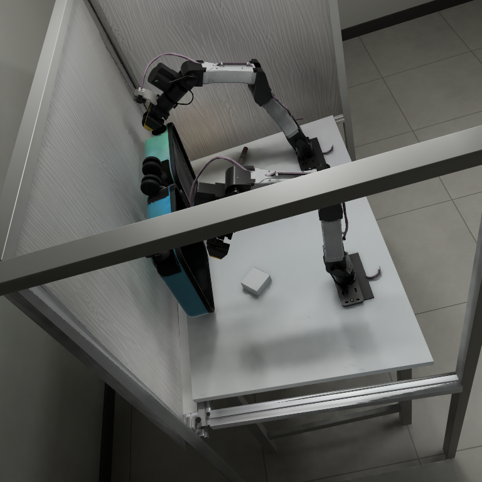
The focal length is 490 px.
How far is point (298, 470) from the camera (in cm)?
198.7
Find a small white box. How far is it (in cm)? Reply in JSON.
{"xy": [253, 282], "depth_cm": 163.0}
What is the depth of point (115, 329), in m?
1.194
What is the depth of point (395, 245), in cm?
252.2
